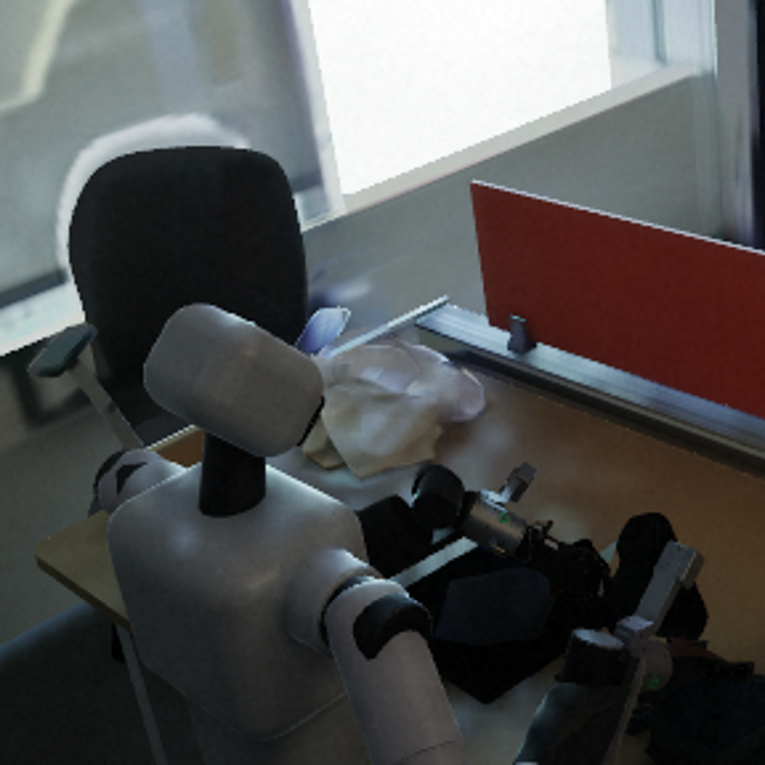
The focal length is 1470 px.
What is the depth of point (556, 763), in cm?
147.9
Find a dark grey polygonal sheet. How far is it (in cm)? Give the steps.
Position in the image: (508, 617)
Edge pixels: (444, 606), (551, 606)
Size in the image = 551 - 444 = 107 px
Physical size ≈ 16.4 cm
Depth = focal length · physical size / size in the image = 1470 · 16.4 / 107 = 225.3 cm
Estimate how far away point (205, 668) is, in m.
1.538
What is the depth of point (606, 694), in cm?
154.8
